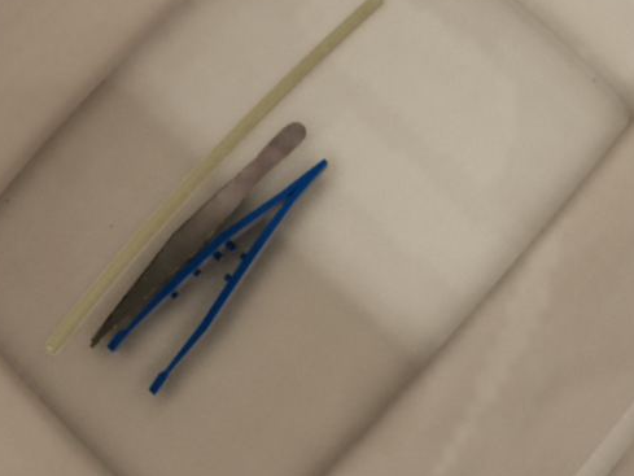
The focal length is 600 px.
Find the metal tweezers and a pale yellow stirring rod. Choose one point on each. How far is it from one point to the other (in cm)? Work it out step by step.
Metal tweezers: pixel (294, 134), depth ~ 22.4 cm
Pale yellow stirring rod: pixel (206, 170), depth ~ 21.7 cm
Offset in the image plane ~ 3.6 cm
Depth offset = 22.4 - 21.7 = 0.7 cm
Total distance = sqrt(offset in the image plane**2 + depth offset**2) = sqrt(3.6**2 + 0.7**2) = 3.7 cm
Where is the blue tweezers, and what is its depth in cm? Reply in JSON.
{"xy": [292, 196], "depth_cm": 21.6}
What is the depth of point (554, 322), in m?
0.158
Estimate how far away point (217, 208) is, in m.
0.218
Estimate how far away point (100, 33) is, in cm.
20.0
